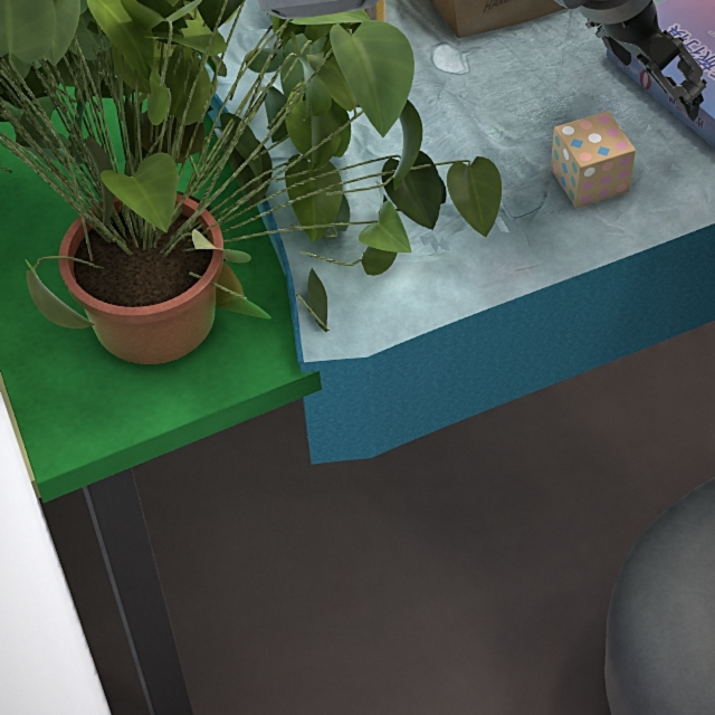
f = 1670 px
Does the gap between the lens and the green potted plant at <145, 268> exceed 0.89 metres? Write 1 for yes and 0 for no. 1
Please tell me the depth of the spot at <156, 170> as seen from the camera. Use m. approximately 1.38 metres
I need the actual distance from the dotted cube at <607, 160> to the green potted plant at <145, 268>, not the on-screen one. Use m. approximately 0.43 metres
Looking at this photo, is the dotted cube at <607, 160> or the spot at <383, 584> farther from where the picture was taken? the spot at <383, 584>
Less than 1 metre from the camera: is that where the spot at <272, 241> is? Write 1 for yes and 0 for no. 0
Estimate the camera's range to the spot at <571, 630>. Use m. approximately 2.12 metres
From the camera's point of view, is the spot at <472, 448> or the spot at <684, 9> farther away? the spot at <472, 448>
